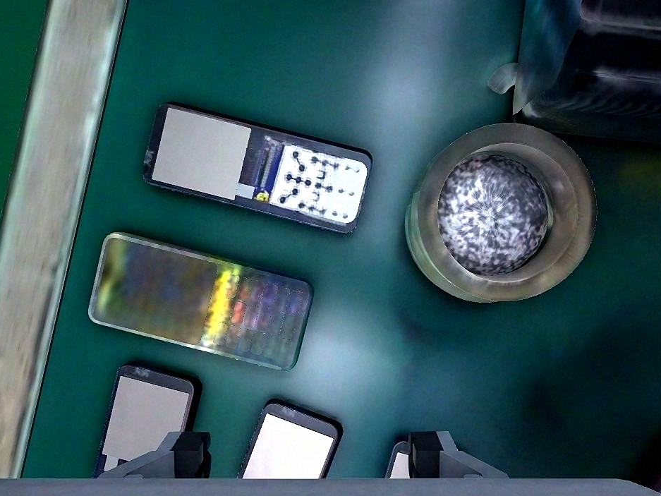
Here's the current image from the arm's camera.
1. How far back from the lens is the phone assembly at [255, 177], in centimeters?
It's about 30.0 centimeters away.
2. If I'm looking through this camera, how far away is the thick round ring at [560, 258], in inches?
Roughly 10.3 inches from the viewpoint.
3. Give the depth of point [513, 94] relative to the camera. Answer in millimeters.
Looks like 301 millimeters.
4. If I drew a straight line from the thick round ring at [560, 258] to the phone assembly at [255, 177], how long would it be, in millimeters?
Somewhere around 172 millimeters.
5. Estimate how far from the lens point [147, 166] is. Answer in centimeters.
About 30.2 centimeters from the camera.
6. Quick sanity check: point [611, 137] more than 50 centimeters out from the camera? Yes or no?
no
